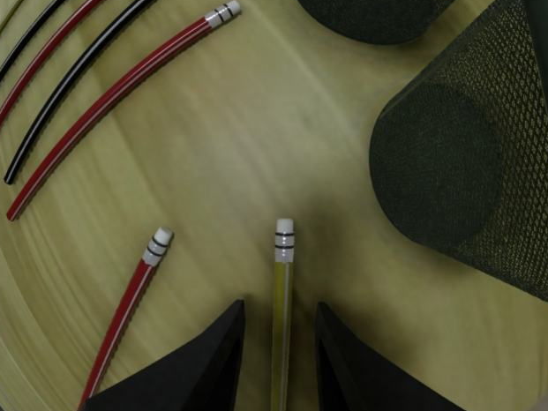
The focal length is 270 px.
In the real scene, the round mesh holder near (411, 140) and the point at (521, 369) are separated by 20.8cm, point to point.
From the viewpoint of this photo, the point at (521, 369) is 11.4cm away.
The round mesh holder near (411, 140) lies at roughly 6.7cm from the camera.
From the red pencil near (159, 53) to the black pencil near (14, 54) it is 13.9cm.
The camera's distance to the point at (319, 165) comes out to 11.1cm.
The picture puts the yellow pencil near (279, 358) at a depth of 11.0cm.
